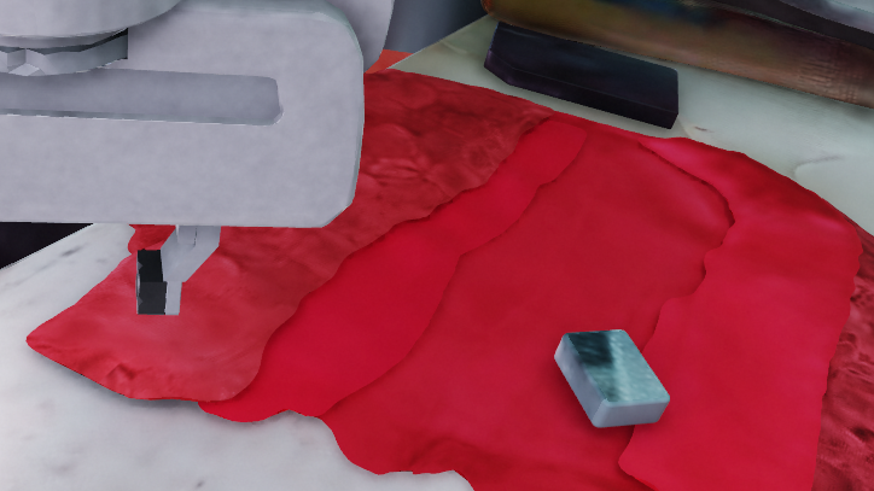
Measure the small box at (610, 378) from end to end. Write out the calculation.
Physical size ≈ 6.7 cm
Opposite edges: (579, 331), (640, 424)
Apparent size = √((640 - 579)² + (424 - 331)²) = 111 px
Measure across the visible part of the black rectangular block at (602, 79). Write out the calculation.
Physical size ≈ 18.1 cm
Opposite edges: (488, 49), (678, 100)
Apparent size = √((678 - 488)² + (100 - 49)²) = 197 px
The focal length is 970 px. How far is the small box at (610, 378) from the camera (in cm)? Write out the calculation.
Depth = focal length · physical size / apparent size = 970 · 6.7 / 111 = 58.5 cm
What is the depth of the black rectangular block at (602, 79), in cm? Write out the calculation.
Depth = focal length · physical size / apparent size = 970 · 18.1 / 197 = 89.1 cm
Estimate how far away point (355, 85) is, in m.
0.283
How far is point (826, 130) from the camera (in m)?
0.948
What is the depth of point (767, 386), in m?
0.632
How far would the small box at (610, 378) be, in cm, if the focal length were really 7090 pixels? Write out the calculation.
Depth = focal length · physical size / apparent size = 7090 · 6.7 / 111 = 428.0 cm
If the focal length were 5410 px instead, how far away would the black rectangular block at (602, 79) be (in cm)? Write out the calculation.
Depth = focal length · physical size / apparent size = 5410 · 18.1 / 197 = 497.1 cm
